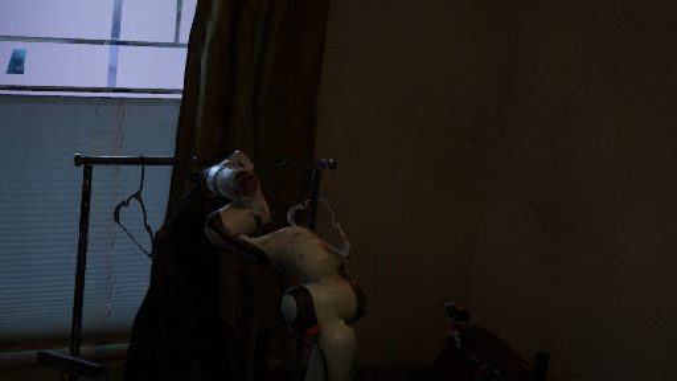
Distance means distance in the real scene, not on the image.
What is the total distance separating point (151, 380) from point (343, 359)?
2.222ft

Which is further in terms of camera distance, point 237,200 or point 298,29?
point 298,29

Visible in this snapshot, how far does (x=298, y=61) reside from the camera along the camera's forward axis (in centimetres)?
483.3

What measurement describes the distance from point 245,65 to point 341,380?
5.102 ft

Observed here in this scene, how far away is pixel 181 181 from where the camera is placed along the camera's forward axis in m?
4.75

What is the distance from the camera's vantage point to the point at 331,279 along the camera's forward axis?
3406 millimetres

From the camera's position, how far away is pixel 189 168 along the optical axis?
15.489 feet

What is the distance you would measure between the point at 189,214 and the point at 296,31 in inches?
47.27

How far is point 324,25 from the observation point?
190.52 inches

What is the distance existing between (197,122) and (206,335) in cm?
98.4

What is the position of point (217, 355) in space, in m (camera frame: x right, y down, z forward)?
(-0.347, 0.472, 4.030)

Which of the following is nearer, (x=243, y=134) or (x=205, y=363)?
(x=205, y=363)

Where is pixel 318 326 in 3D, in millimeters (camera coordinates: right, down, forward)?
(-49, 321, 3337)

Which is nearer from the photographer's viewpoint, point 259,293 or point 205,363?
point 205,363

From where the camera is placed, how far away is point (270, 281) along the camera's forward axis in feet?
15.92

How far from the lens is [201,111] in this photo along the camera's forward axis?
4628 millimetres

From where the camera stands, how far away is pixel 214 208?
3.73 m
